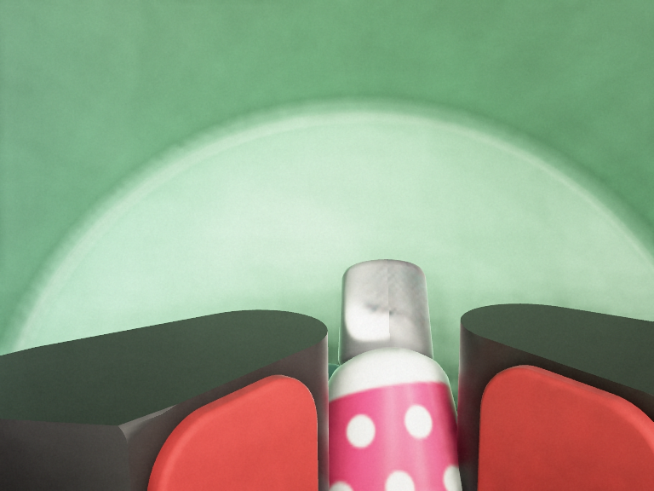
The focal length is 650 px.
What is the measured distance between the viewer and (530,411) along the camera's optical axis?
0.301 feet

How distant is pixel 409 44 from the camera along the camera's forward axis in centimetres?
17.3

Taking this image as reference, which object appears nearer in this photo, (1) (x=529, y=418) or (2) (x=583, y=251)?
(1) (x=529, y=418)

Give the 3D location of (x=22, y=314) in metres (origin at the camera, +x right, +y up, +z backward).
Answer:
(-0.093, -0.021, -0.197)

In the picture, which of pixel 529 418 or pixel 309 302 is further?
pixel 309 302

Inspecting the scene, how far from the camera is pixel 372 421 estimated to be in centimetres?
11.1

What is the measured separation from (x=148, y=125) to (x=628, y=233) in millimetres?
149

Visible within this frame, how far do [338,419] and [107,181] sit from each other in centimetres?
11.7

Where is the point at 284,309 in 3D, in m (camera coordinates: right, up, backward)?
(-0.013, -0.020, -0.200)

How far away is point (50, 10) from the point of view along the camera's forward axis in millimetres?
126

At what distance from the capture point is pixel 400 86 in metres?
0.196

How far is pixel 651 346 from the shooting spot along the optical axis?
3.79 inches

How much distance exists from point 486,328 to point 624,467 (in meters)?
0.031

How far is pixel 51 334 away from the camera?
199 mm

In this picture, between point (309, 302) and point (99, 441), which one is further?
point (309, 302)

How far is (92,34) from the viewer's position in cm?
13.8

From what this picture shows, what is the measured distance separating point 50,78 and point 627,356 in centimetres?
12.7

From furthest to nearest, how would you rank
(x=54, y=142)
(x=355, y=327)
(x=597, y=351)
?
(x=54, y=142), (x=355, y=327), (x=597, y=351)

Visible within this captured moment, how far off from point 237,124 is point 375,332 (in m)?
0.109

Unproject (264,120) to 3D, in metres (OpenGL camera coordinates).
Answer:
(-0.020, 0.040, -0.208)

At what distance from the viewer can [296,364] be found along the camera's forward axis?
0.095 metres

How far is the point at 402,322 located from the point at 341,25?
8.3 cm

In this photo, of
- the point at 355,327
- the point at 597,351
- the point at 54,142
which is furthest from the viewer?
the point at 54,142
